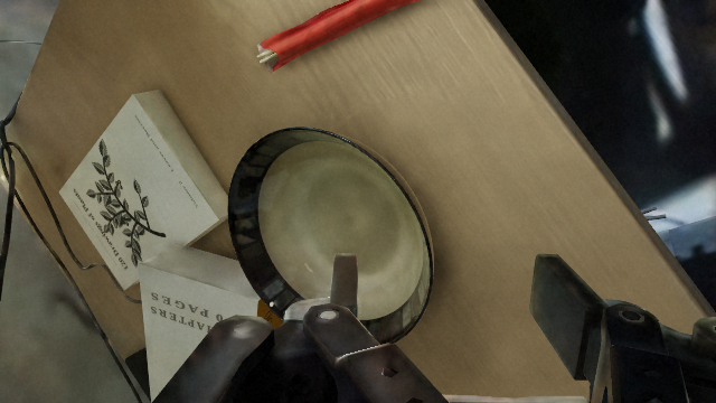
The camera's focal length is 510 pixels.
the white book at pixel column 145, row 175 → the spot at column 163, row 226 length: 6 centimetres
3D dist the spot at column 715, row 303 to the spot at column 265, row 346: 87 centimetres
depth at the spot at column 265, row 346: 11 centimetres
range to the white book at pixel column 145, row 175: 55 centimetres
